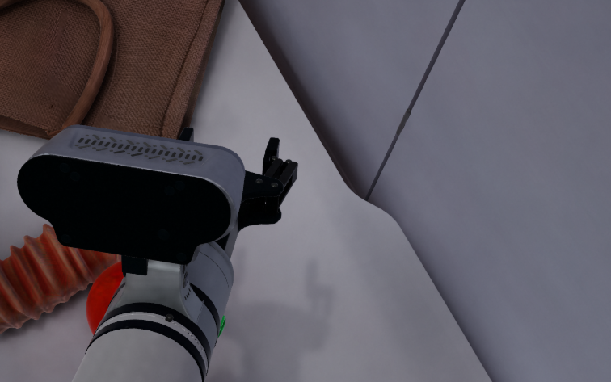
What's the camera depth reading for point [264, 102], in millimetres? Return JSON.
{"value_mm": 807}
Guess how far point [309, 308] is from the lens. (in millimetres) Return JSON.
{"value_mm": 737}
From the viewpoint of this shot, is point [7, 263] under 2000 millimetres away? Return JSON.
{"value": true}
